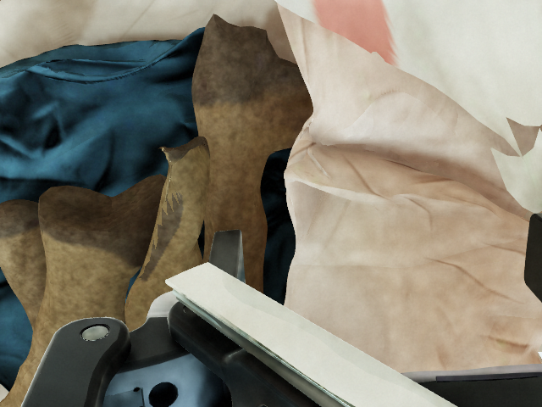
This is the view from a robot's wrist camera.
Do you think the spot at x=41, y=125 or the spot at x=234, y=309 is closer to the camera?
Answer:
spot at x=234, y=309
What is the distance between the camera and the spot at x=152, y=181 (inches)? No need to be exact. Digits only.
Answer:
8
distance camera the spot at x=15, y=203
Measure in inches. No need to be exact. Digits only.
Answer:
9
How far back from the lens is the spot at x=291, y=92 (inches)? No need to be exact. Digits only.
Answer:
9
Guess how far the spot at x=39, y=302 is from the lens. Measure in inches. No need to be exact. Digits only.
Answer:
9
Please report the distance between the lens and the spot at x=63, y=169. Measure in inches. No need to be exact. Digits only.
Answer:
9
